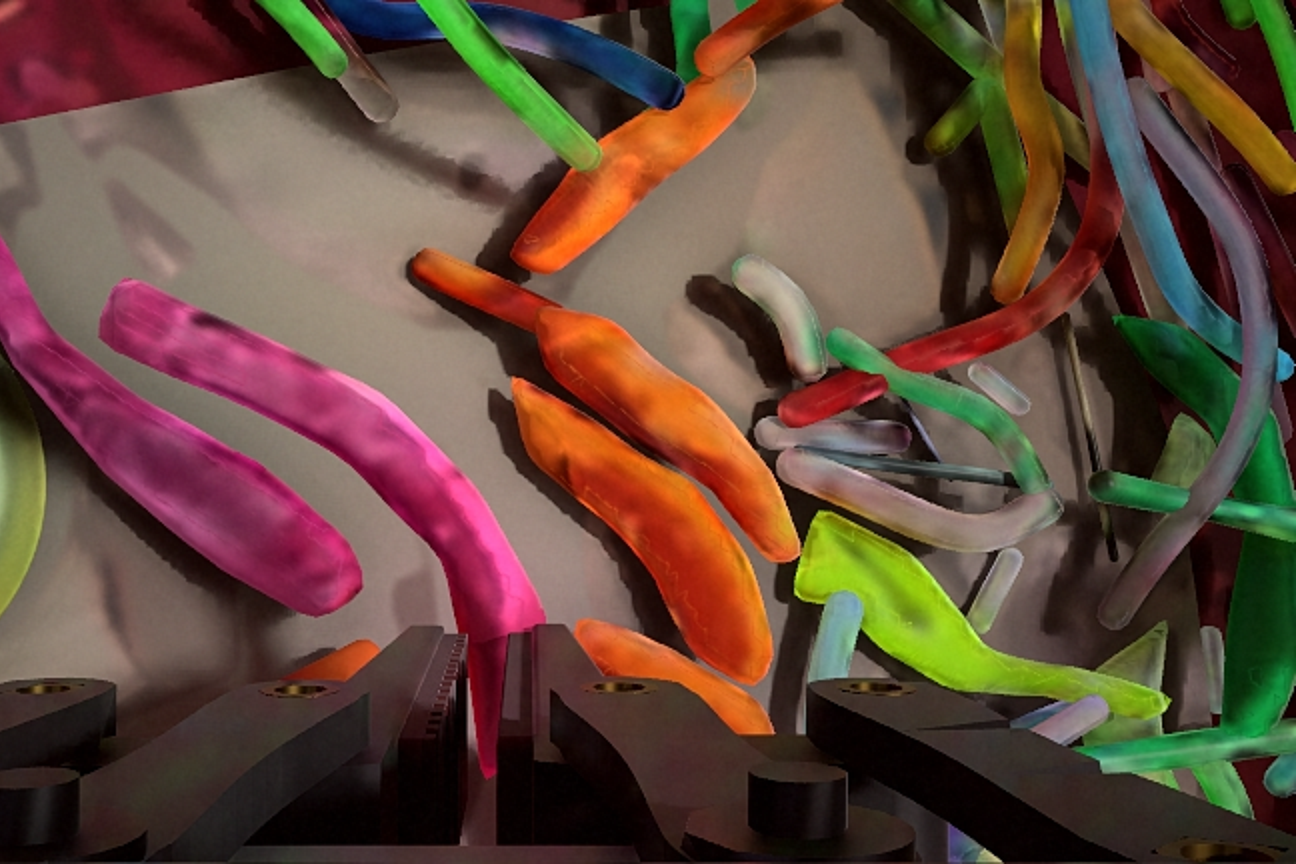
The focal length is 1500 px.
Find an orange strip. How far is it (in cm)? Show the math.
Pixel: (627, 377)
Endpoints: (467, 262), (791, 520)
Size in pixels = √((791 − 467)² + (520 − 262)²) = 414 px
Physical size ≈ 7.1 cm
Distance = focal length × physical size ÷ size in pixels = 1500 × 7.1 ÷ 414 = 25.7 cm
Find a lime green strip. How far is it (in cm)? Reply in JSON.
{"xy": [947, 659], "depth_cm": 27.4}
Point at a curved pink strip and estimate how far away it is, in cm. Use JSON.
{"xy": [349, 433], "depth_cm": 19.1}
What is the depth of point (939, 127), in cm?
28.7
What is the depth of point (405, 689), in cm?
14.3
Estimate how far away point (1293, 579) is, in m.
0.285
